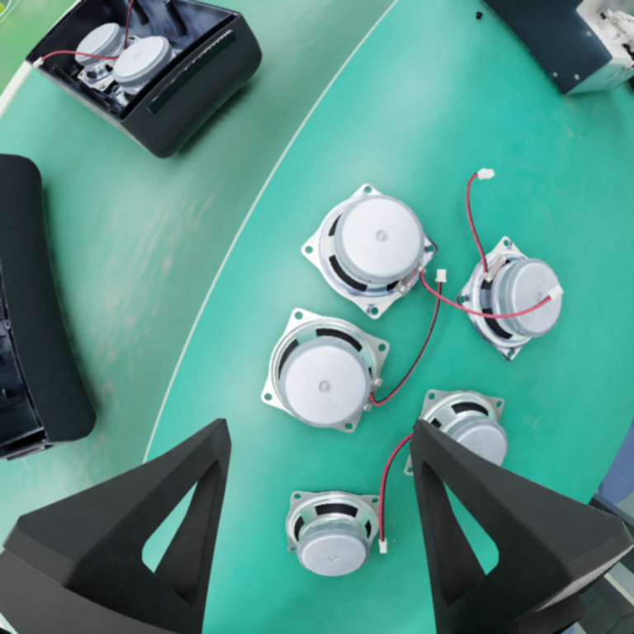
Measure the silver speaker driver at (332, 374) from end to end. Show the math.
Real size ≈ 6.7 cm
Edges: (273, 349), (375, 393)
Size in the image = sqrt((375 - 273)^2 + (393 - 349)^2) = 111 px
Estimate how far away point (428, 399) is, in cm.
18.3
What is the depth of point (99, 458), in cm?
19.2
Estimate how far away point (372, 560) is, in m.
0.190
